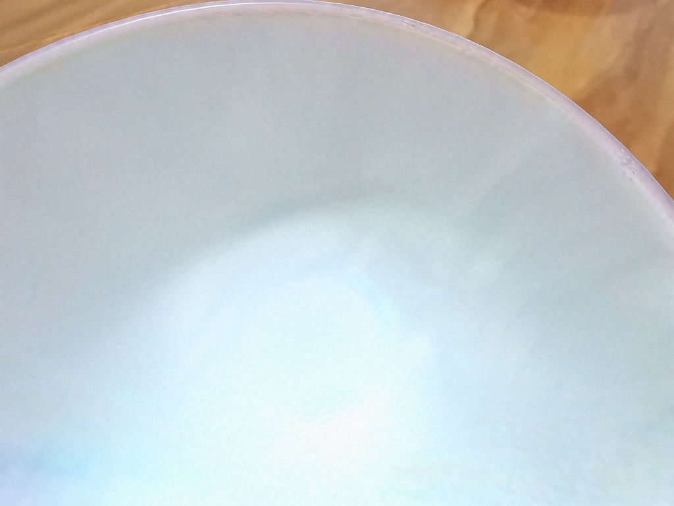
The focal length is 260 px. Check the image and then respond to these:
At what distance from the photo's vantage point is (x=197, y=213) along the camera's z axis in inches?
2.82

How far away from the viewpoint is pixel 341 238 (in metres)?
0.088

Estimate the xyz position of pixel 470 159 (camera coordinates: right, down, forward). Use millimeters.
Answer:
(32, -22, 62)

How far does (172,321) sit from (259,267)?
0.090 ft

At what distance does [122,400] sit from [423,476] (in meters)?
0.072

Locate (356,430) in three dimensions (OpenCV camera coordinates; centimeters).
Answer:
(0.5, 5.0, 7.3)

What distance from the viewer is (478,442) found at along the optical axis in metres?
0.062

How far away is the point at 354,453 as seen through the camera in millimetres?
70

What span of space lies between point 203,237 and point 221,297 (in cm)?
1.9

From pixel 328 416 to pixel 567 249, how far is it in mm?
72

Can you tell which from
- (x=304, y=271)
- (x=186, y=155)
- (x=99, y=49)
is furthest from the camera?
(x=304, y=271)

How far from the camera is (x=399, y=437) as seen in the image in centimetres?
7.1

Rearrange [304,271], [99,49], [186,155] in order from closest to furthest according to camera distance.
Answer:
[99,49], [186,155], [304,271]

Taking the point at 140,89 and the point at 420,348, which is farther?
the point at 420,348

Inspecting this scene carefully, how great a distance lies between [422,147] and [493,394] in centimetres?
6.4

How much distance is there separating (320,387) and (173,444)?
0.123 ft

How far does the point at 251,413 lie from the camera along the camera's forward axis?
0.239 feet

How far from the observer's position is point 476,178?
0.064 metres

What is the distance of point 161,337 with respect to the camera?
0.226 ft

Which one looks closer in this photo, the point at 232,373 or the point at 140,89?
the point at 140,89

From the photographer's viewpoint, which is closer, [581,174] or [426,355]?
[581,174]

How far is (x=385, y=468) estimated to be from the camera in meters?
0.067

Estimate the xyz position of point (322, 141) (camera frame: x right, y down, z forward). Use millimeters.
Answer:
(-4, -30, 71)
